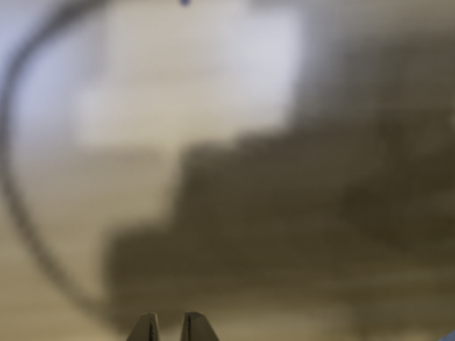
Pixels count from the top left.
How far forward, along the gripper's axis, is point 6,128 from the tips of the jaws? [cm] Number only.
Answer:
7.3
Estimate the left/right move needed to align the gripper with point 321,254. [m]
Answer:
0.058 right
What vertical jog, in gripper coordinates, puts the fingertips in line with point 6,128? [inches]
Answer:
0.9 up
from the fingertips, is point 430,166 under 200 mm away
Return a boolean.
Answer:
true
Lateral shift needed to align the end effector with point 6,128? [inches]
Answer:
2.1 left
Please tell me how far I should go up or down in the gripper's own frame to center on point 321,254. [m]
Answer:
0.027 down
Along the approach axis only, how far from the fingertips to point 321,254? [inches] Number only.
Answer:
2.6
